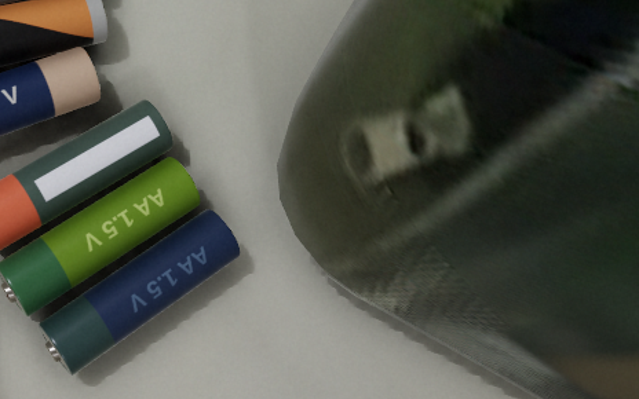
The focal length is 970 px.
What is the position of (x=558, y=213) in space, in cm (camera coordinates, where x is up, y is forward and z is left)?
(-0.2, 15.7, -3.7)

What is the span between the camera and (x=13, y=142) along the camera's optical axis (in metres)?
0.228

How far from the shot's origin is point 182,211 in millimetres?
231

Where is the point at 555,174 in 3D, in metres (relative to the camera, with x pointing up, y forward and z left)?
(0.004, 0.148, -0.034)

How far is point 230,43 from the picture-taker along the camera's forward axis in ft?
0.827

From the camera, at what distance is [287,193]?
0.225 metres

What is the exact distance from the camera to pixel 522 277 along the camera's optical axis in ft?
0.600

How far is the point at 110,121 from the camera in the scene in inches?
8.91

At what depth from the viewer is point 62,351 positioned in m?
0.214

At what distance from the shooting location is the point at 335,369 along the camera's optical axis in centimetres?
25.4

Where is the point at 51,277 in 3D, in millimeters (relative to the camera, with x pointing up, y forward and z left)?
(-18, 215, 60)

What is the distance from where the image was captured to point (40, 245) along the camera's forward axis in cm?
21.7

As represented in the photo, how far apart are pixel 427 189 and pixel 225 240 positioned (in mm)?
75

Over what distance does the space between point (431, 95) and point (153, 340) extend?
11.4 cm

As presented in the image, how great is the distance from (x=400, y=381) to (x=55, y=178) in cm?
10.4
